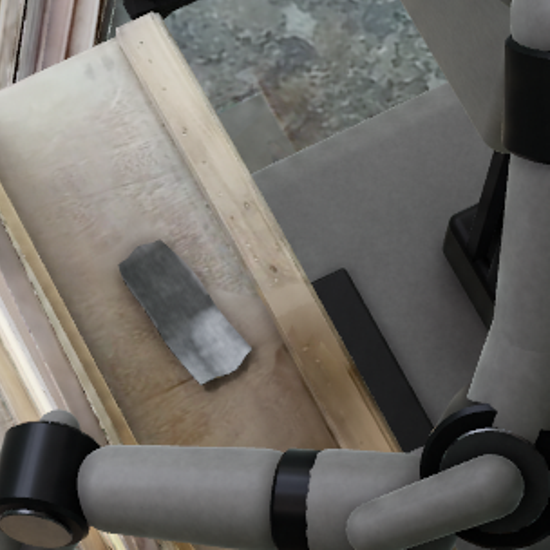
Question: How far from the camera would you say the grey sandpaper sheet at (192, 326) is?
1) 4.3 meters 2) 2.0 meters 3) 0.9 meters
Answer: 2

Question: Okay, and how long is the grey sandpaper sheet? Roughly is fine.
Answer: 0.1 meters

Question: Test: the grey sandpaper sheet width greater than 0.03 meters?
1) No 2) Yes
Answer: 2

